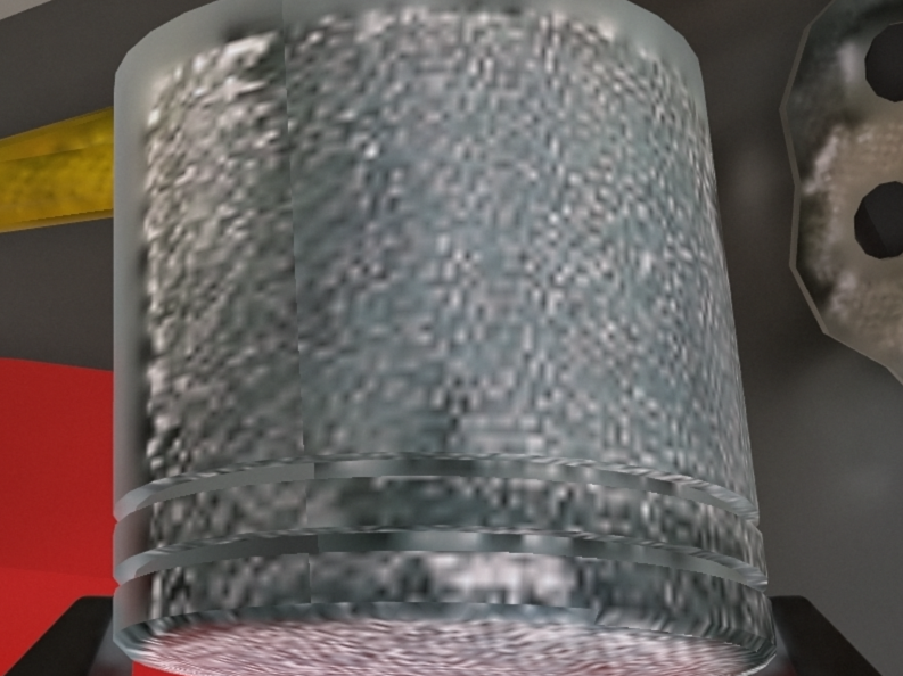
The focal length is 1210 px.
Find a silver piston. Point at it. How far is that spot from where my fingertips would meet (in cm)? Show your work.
Where the fingertips would meet: pixel (423, 631), depth ~ 12.3 cm
Silver piston: pixel (413, 364), depth ~ 9.6 cm
Ahead = object depth - fingertip depth = 9.6 - 12.3 = -2.7 cm
Right of the fingertips ~ 0.0 cm
Down from the fingertips ~ -2.9 cm
Distance = sqrt(ahead**2 + right**2 + down**2) = sqrt((-2.7)**2 + 0.0**2 + (-2.9)**2) = 4.0 cm
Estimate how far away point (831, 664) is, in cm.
10.9
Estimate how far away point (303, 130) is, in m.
0.105
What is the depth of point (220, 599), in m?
0.095
